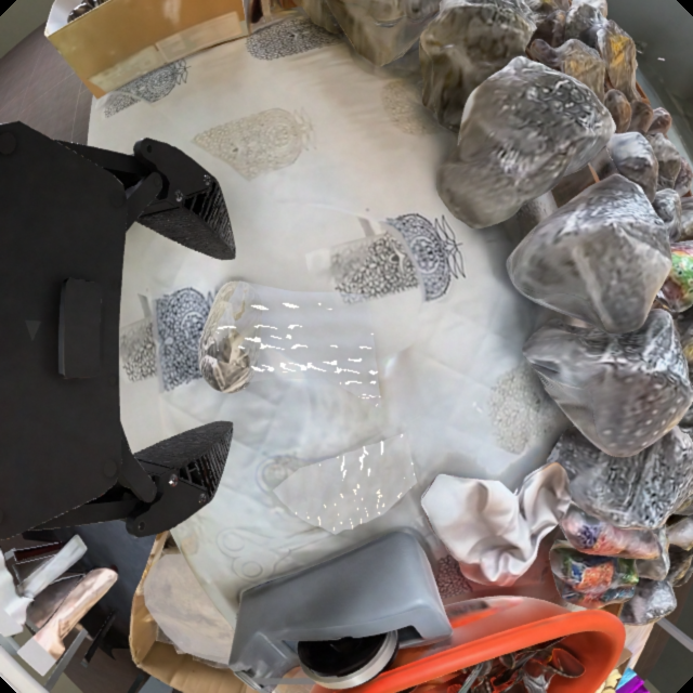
- 3D distance between the grey tape dispenser seen at column 263, row 644 and the translucent plastic sheet seen at column 347, row 500 (inches): 6.3
- the grey tape dispenser seen at column 263, row 644 vs pixel column 576, row 245 closest: pixel column 576, row 245
- d(pixel column 589, row 434, the white cloth rag seen at column 506, row 545) (inches): 4.7
